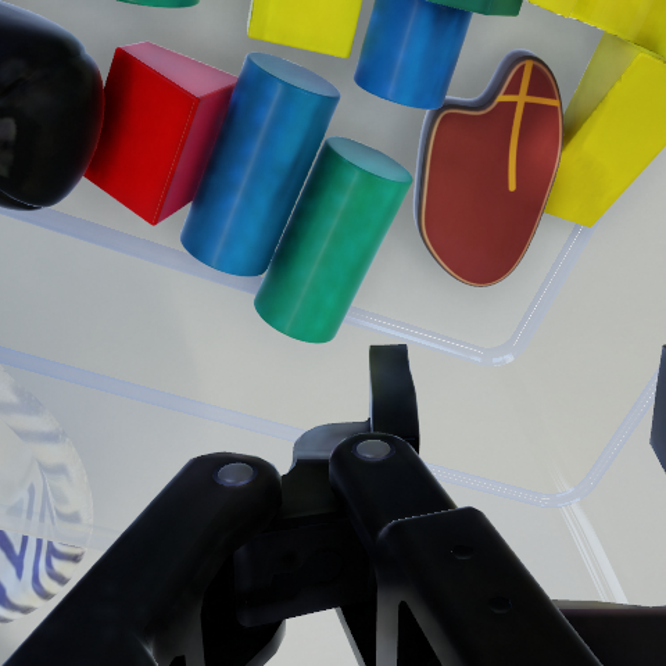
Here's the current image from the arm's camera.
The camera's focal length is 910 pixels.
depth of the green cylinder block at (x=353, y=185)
10.4 inches.
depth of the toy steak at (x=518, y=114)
10.9 inches.
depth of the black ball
8.6 inches.
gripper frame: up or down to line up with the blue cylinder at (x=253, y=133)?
Up.
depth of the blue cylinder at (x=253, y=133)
10.0 inches.
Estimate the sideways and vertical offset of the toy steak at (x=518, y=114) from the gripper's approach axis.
0.6 inches to the right, 1.2 inches up.
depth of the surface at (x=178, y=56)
10.3 inches.
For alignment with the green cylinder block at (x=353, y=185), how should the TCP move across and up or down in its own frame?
1.3 inches to the left, 0.5 inches up.
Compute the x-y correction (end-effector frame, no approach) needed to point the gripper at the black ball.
4.4 inches to the left, 1.8 inches up.
